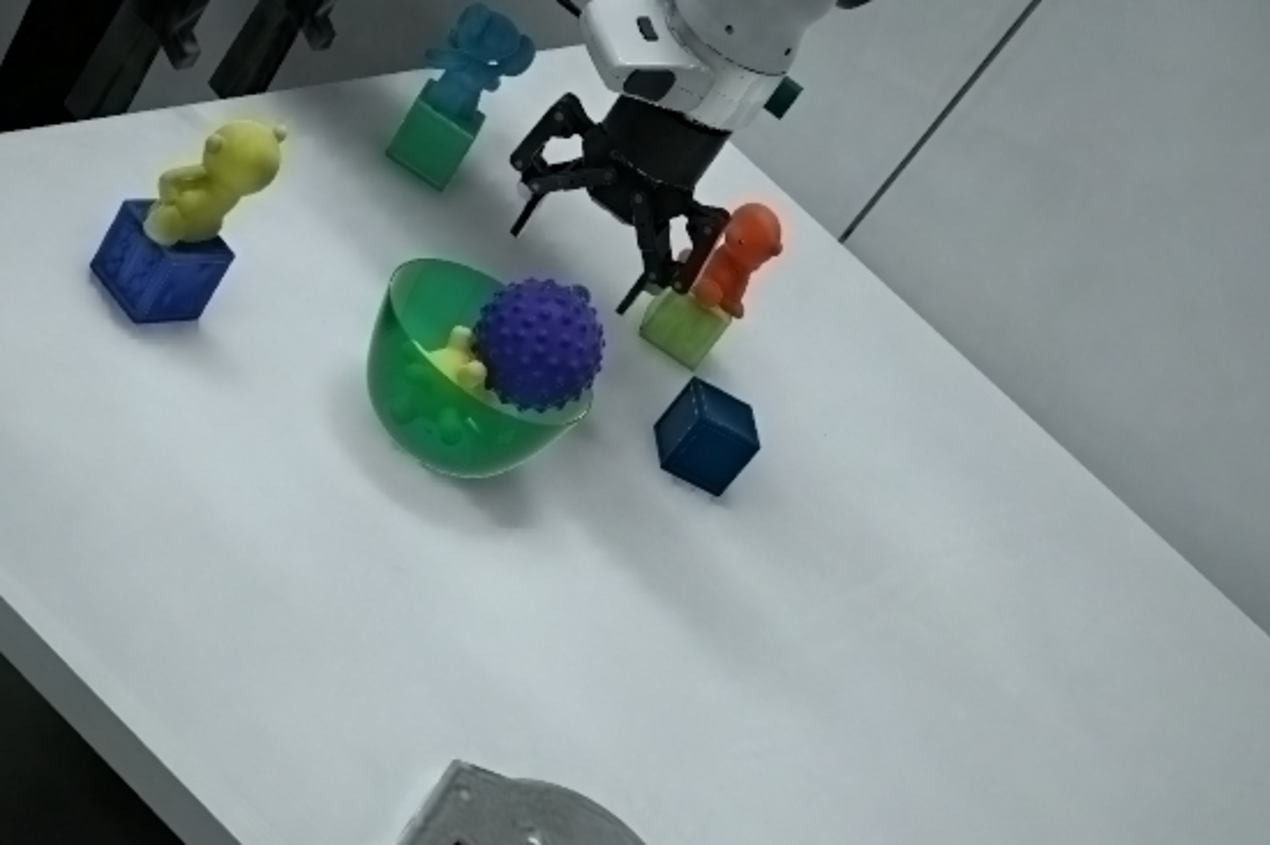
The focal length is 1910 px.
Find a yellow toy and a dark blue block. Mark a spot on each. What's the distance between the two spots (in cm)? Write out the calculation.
Yellow toy: pixel (243, 160), depth ≈ 111.7 cm
Dark blue block: pixel (705, 414), depth ≈ 137.4 cm
Gap in the image plane ≈ 32.0 cm
Depth gap = 137.4 − 111.7 = 25.7 cm
Total distance = √(gap in the image plane² + depth gap²) = √(32.0² + 25.7²) = 41.0 cm
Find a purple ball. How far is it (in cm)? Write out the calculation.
Pixel: (562, 331)
Edges: (530, 410), (545, 279)
Size in the image = √((545 − 530)² + (410 − 279)²) = 132 px
Actual size ≈ 8.3 cm
Depth = focal length × actual size ÷ size in the image = 1910 × 8.3 ÷ 132 = 120.1 cm
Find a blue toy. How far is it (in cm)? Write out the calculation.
Pixel: (469, 75)
Edges: (433, 105), (512, 22)
Size in the image = √((512 − 433)² + (105 − 22)²) = 115 px
Actual size ≈ 8.7 cm
Depth = focal length × actual size ÷ size in the image = 1910 × 8.7 ÷ 115 = 144.5 cm
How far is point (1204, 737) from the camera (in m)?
1.606
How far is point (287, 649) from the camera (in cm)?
103.5
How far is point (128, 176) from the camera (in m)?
1.272
